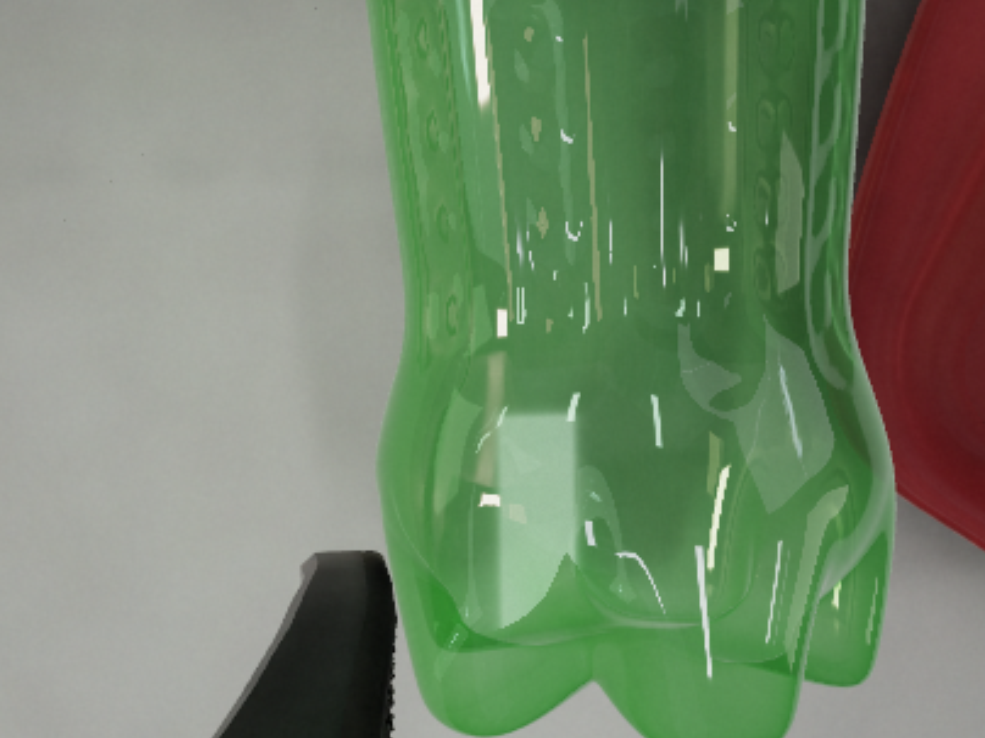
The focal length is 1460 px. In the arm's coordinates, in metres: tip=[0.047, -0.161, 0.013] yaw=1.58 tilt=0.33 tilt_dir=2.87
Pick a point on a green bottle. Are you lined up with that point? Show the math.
Green bottle: pixel (579, 449)
Going straight down, the gripper lands at: (755, 539)
Error right in the image ~ -0.018 m
Error up in the image ~ 0.008 m
Image right, in the arm's axes = (cos(yaw), sin(yaw)) = (cos(1.58), sin(1.58)) = (-0.009, 1.000)
Image up, in the arm's axes = (-sin(yaw), cos(yaw)) = (-1.000, -0.009)
Move = error right * image right + error up * image up = -0.018 * (-0.009, 1.000) + 0.008 * (-1.000, -0.009) = (-0.008, -0.018) m
Goal = tip + move = (0.047, -0.161) + (-0.008, -0.018) = (0.039, -0.179) m
Length of the move = sqrt((-0.008)**2 + (-0.018)**2) = 0.01970 m
Lined up (within 0.02 m)? 0.01970 < 0.02, so yes
